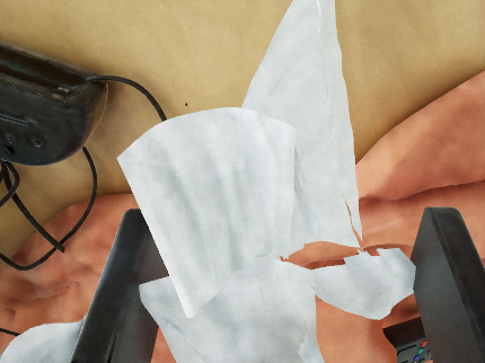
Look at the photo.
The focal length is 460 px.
To line up with the black cord located at (3, 166), the gripper must shift left.
For the fingertips to be even with the black cord located at (3, 166), the arm must advance 18 cm.
Between the spot at (71, 233) and the spot at (344, 186), the end effector is closest to the spot at (344, 186).
